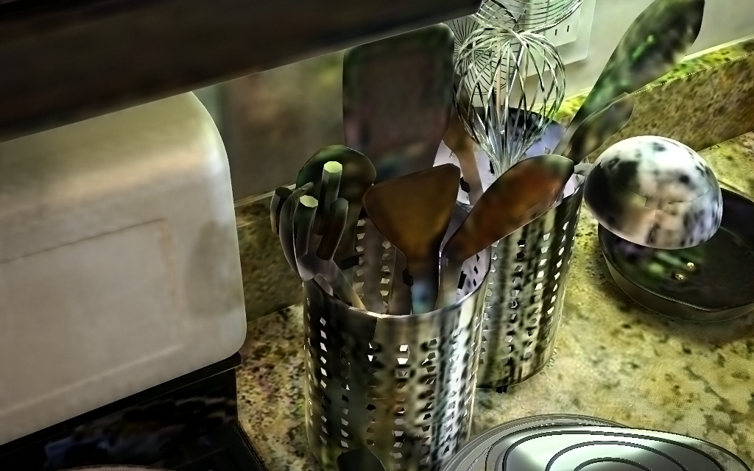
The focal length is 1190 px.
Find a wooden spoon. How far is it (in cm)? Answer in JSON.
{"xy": [504, 213], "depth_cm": 74.7}
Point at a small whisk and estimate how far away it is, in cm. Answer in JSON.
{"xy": [515, 159], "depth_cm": 78.7}
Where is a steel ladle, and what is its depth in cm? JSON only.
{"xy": [660, 200], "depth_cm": 71.7}
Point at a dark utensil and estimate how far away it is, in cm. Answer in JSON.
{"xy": [590, 137], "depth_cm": 80.5}
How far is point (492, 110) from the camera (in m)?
0.858
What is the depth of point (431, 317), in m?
0.711
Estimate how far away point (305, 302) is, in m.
0.761
